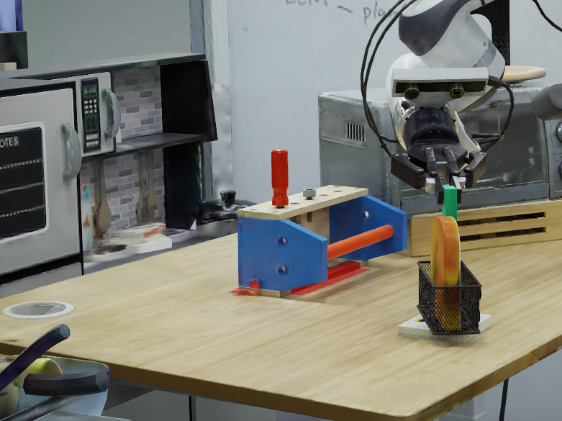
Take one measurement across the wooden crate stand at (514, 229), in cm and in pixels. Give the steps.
Physical span ≈ 6.9 cm
Endpoints: (511, 204), (516, 245)
Span in the image = sqrt((516 - 511)^2 + (245 - 204)^2) = 41 px
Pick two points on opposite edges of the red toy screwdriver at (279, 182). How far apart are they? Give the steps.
Physical span ≈ 8.6 cm
Endpoints: (279, 148), (279, 208)
Span in the image = 208 - 148 = 60 px
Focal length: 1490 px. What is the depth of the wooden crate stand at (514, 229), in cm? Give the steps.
Distance = focal length * physical span / span in the image = 1490 * 6.9 / 41 = 250.8 cm
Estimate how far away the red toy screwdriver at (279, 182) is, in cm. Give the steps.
Distance = focal length * physical span / span in the image = 1490 * 8.6 / 60 = 213.6 cm
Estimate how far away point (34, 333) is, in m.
1.899
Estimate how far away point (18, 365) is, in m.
1.072
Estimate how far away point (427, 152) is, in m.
2.003
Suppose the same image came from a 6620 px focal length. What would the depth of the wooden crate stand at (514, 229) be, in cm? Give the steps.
Distance = focal length * physical span / span in the image = 6620 * 6.9 / 41 = 1114.1 cm
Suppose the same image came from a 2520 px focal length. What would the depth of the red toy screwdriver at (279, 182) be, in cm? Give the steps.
Distance = focal length * physical span / span in the image = 2520 * 8.6 / 60 = 361.2 cm
